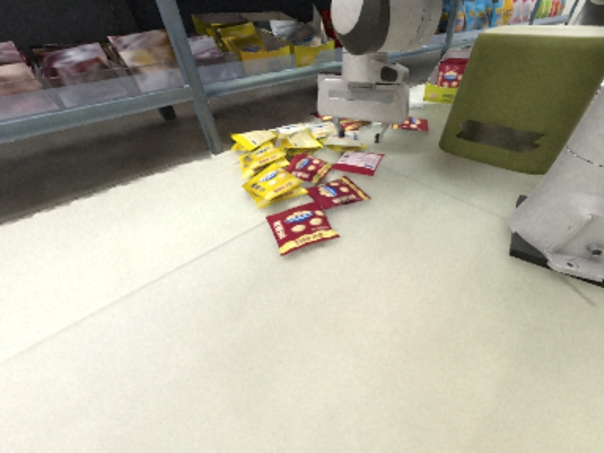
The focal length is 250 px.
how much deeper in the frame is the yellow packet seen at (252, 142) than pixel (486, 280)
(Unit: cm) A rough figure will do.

39

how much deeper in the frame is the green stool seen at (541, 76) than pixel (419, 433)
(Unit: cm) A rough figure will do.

19

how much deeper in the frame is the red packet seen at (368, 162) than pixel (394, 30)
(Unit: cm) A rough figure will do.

25

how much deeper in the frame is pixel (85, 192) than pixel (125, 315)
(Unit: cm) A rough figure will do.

27

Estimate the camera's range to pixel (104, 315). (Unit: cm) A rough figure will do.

37

